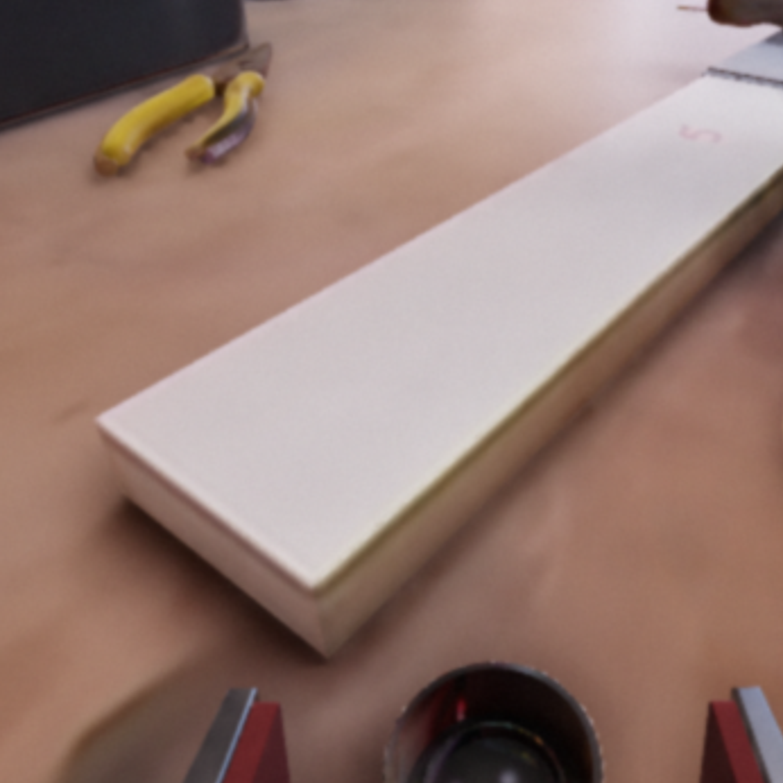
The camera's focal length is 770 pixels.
Project the fingertip-to-yellow pliers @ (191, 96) vector onto the approach axis: how long is it? No need to be exact. 0.30 m
closest to fingertips? point (220, 342) / the long white board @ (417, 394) the long white board
Estimate how much forward motion is left before the fingertips draw level with point (78, 191). No need to be exact. 0.22 m
Measure how far point (496, 399) is from the gripper's fingertips. No need to be exact. 0.07 m
What vertical correction in the tool frame aligns the tool tip with the yellow pliers? No need to be exact. up by 0.06 m
Does the yellow pliers sit on the left-hand side of the gripper in this picture? yes
What's the left-right separation from the fingertips to point (78, 191)? No need to be exact. left by 0.16 m
For point (78, 191), give the up-or-down offset from the gripper's boresight in the wrist image. No need to be exact. up by 0.03 m
